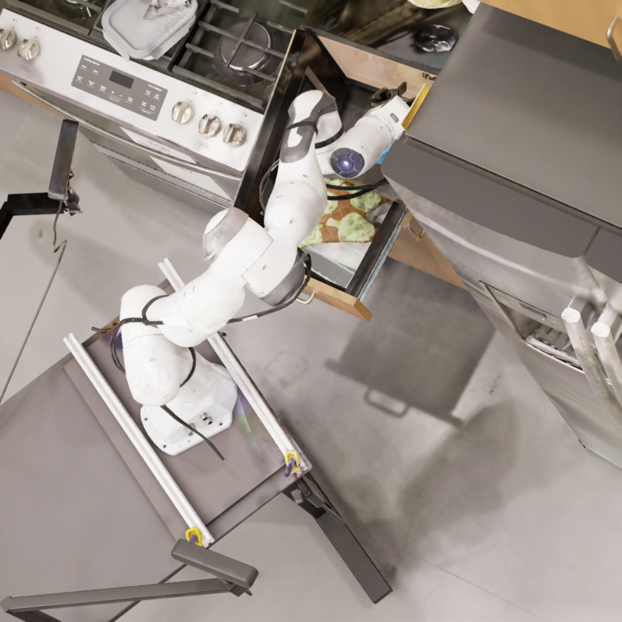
What's the camera's distance to the stove knob @ (206, 126), in metres? No need to be exact.
Answer: 5.0 m
Camera-to-point at (448, 228) range, in metres? No need to be exact.
Answer: 4.0 m
How far is the lidded dish @ (139, 36) from me, looking through this camera, in metres? No need to be exact.
Answer: 5.1 m
What depth would a depth sensor at the camera report for the open drawer @ (359, 285), in metres? No need to be exact.
Answer: 5.0 m
the depth at the point at (318, 301), in metres? No need to be exact.
Answer: 5.8 m
